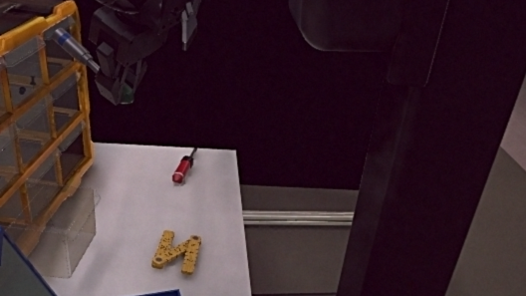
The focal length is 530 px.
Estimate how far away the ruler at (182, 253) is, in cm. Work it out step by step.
True span ≈ 6.8 cm
Edge pixels: (157, 248), (197, 256)
Span in pixels = √((197 − 157)² + (256 − 248)²) = 41 px
Distance from the camera = focal length × true span / span in pixels = 530 × 6.8 / 41 = 87.9 cm
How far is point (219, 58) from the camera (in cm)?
198.4
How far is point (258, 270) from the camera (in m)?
1.833
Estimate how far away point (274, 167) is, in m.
2.271
